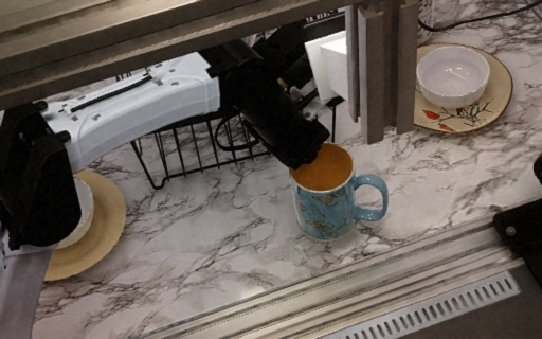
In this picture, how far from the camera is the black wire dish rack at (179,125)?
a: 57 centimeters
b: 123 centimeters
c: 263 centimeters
b
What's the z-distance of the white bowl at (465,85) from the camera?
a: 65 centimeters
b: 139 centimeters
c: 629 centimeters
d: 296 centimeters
b
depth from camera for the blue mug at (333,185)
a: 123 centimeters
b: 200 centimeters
a
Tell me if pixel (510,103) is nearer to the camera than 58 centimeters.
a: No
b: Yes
a
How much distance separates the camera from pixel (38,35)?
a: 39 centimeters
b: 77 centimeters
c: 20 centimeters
a
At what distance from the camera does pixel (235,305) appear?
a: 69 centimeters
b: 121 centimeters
b
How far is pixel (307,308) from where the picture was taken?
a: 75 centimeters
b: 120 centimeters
b
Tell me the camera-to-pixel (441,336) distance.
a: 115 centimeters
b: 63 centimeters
a
